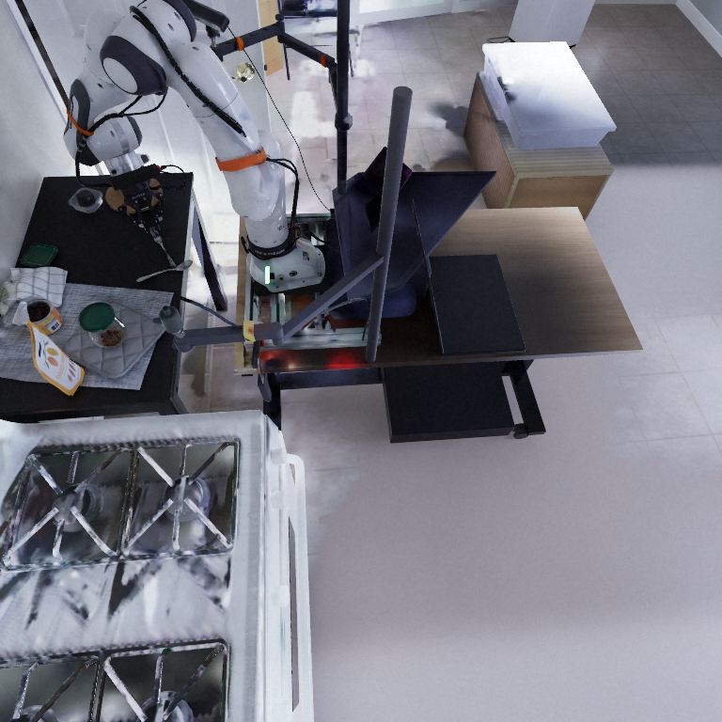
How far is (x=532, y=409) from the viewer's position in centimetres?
202.7

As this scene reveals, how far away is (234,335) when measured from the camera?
2.822 ft

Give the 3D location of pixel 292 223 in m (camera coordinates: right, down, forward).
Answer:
(-0.180, -0.363, 1.294)

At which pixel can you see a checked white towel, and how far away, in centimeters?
[46,287], 141.8 centimeters

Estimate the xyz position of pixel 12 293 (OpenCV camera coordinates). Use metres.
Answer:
(-0.950, -0.183, 1.339)

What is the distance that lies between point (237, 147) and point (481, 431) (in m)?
1.33

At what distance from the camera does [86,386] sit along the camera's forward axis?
1.30 metres

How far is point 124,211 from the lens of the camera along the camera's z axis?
142.9 cm

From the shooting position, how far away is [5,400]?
126.5 centimetres

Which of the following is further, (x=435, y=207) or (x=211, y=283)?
(x=211, y=283)

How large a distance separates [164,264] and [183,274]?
7.0cm

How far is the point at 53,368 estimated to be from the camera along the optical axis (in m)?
1.19

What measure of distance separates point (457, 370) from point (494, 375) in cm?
15.0

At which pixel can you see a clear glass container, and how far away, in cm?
[116, 337], 130.1 cm

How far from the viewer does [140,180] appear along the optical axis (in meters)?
1.35

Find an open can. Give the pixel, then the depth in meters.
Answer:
[54,320], 1.351 meters

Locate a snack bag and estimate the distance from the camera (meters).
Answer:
[51, 365], 1.190 meters

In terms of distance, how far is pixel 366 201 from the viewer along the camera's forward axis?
1.52 meters

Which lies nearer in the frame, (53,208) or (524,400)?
(53,208)

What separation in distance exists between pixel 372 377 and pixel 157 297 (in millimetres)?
934

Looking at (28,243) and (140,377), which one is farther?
(28,243)
